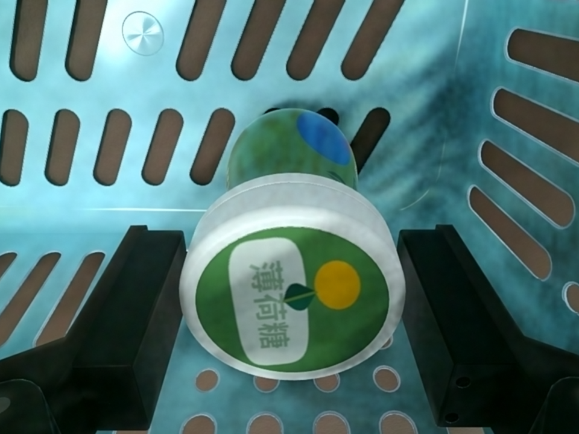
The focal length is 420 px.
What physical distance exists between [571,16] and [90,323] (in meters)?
0.14

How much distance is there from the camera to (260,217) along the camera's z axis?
88 millimetres

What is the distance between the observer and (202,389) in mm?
272

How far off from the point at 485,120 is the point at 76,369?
0.499 ft

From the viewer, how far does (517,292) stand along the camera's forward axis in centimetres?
13.7

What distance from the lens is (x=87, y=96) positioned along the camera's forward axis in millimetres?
172

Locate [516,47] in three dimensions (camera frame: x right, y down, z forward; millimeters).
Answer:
(90, -67, 167)

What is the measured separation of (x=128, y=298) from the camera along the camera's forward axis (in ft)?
0.29

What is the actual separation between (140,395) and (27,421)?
0.83 inches

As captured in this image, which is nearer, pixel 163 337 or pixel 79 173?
pixel 163 337

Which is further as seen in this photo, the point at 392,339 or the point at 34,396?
the point at 392,339

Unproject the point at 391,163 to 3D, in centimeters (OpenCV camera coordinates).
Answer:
(4.6, -2.4, 18.9)

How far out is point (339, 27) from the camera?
0.524ft

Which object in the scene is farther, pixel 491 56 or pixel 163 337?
pixel 491 56

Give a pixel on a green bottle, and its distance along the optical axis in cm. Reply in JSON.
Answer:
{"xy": [300, 300], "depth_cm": 9.9}

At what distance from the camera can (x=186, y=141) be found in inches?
7.18

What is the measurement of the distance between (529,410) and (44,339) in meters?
0.26

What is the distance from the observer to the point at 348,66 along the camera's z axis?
170 mm
